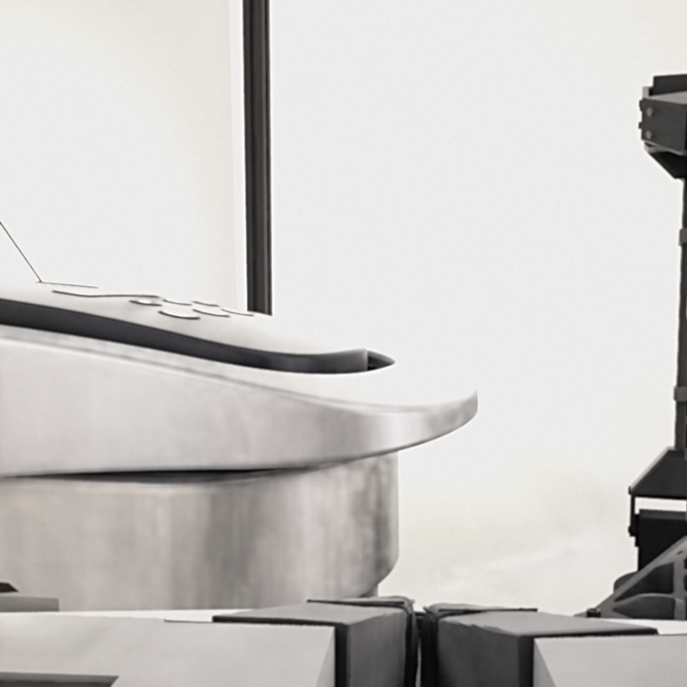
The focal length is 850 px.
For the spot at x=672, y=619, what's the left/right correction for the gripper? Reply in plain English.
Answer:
The left/right gap between the gripper fingers and the spot at x=672, y=619 measures 9.2 cm right.
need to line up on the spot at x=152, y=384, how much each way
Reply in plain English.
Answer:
Relative to where the gripper currently aims, the spot at x=152, y=384 lies 5.0 cm left and 3.1 cm up.
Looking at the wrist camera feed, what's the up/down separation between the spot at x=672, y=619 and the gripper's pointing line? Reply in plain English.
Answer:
In the gripper frame, the vertical correction needed to align with the spot at x=672, y=619 is 7.4 cm down.
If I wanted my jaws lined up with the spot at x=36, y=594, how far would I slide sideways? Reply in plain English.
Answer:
To line the gripper up with the spot at x=36, y=594, it needs to move 7.8 cm left.
